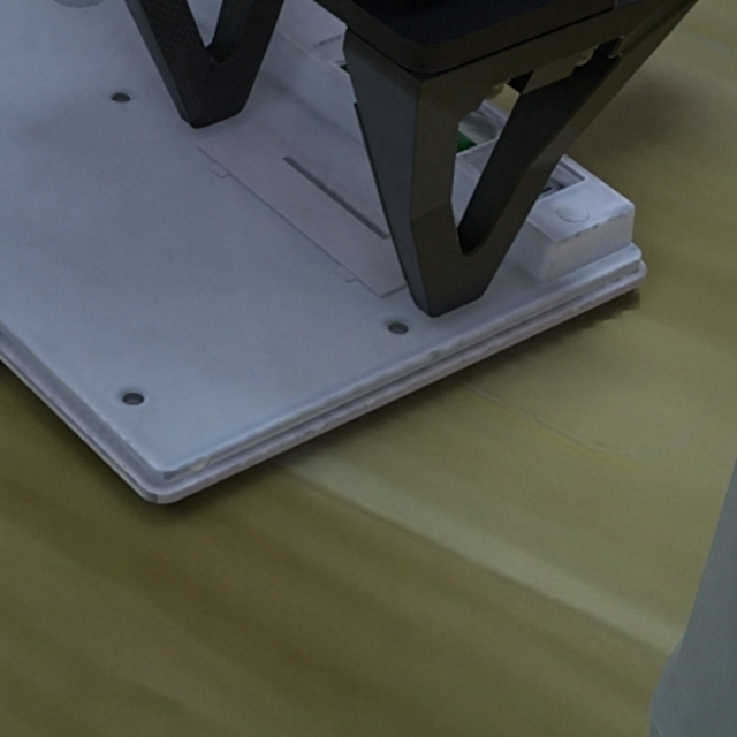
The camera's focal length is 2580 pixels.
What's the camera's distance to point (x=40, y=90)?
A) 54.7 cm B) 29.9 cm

A

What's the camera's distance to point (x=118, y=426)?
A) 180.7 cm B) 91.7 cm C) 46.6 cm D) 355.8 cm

C

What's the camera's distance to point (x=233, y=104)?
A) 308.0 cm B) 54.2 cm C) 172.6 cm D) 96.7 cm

B

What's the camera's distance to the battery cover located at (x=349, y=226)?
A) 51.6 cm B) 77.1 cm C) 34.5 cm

A

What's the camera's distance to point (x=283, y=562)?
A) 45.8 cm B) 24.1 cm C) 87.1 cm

A

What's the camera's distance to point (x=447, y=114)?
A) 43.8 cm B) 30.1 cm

A

